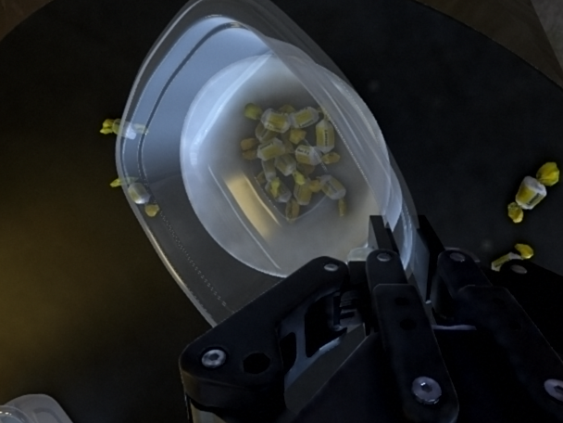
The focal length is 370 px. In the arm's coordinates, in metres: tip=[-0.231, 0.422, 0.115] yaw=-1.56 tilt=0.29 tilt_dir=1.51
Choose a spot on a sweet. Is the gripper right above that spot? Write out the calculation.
Sweet: at (549, 173)
Spot straight below the gripper: (418, 159)
Error right in the picture ≈ 0.095 m
Error up in the picture ≈ 0.000 m
Picture right, in the arm's axes = (cos(yaw), sin(yaw)) = (cos(-1.56), sin(-1.56)) = (0.011, -1.000)
Picture up, in the arm's axes = (-sin(yaw), cos(yaw)) = (1.000, 0.011)
Move = error right · picture right + error up · picture up = 0.095 · (0.011, -1.000) + 0.000 · (1.000, 0.011) = (0.001, -0.095) m
Target = tip + move = (-0.231, 0.422) + (0.001, -0.095) = (-0.230, 0.327) m
Length of the move = √(0.001² + (-0.095)²) = 0.095 m
Lined up (within 0.02 m)? 0.095 ≥ 0.02, so no
